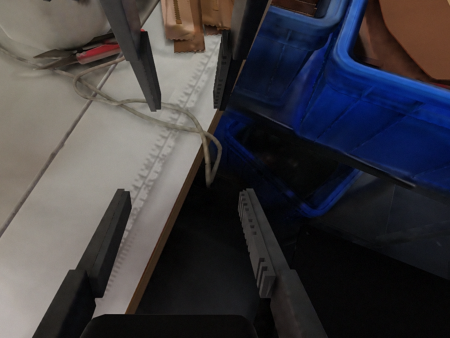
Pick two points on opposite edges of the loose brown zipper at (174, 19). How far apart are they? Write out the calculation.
True size ~ 3.2 cm
Edge pixels: (163, 21), (192, 18)
Size in the image = sqrt((192 - 163)**2 + (21 - 18)**2) = 29 px
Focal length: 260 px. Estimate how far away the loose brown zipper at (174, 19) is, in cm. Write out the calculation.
Depth = focal length * true size / size in the image = 260 * 3.2 / 29 = 28.7 cm
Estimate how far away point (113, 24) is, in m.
0.091
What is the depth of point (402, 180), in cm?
49.4
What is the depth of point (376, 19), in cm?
42.9
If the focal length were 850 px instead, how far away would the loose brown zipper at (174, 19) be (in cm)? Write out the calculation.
Depth = focal length * true size / size in the image = 850 * 3.2 / 29 = 93.8 cm
